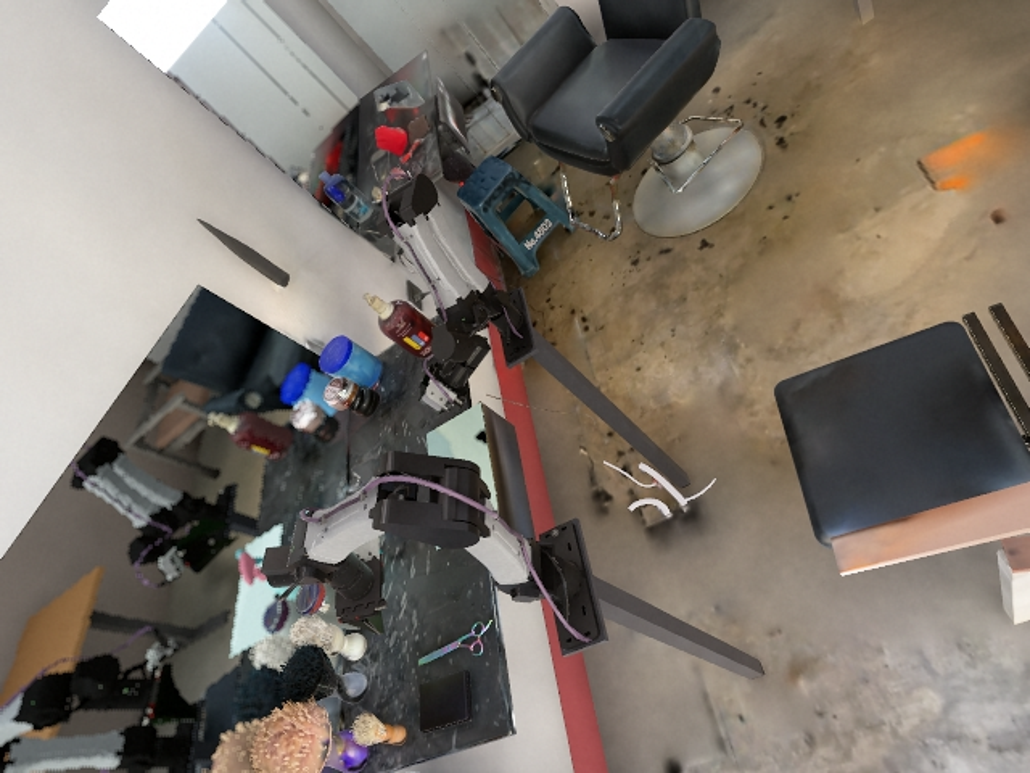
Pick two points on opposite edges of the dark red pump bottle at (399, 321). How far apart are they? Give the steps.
True size ~ 9.8 cm
Opposite edges: (388, 338), (411, 305)
Size in pixels = sqrt((411 - 388)**2 + (338 - 305)**2) = 40 px
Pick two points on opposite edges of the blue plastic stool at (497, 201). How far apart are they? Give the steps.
True size ~ 45.8 cm
Opposite edges: (470, 177), (539, 238)
Size in pixels = sqrt((539 - 470)**2 + (238 - 177)**2) = 92 px
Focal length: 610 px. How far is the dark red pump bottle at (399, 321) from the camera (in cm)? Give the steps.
Distance from the camera = focal length * true size / size in pixels = 610 * 9.8 / 40 = 149.4 cm
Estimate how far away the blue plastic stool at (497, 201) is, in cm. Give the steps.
Distance from the camera = focal length * true size / size in pixels = 610 * 45.8 / 92 = 303.7 cm
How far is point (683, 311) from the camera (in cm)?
245.0
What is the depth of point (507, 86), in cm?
247.2
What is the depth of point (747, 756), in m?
1.645
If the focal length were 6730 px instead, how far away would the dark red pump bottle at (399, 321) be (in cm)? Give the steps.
Distance from the camera = focal length * true size / size in pixels = 6730 * 9.8 / 40 = 1648.8 cm
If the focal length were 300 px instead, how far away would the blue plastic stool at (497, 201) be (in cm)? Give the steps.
Distance from the camera = focal length * true size / size in pixels = 300 * 45.8 / 92 = 149.3 cm
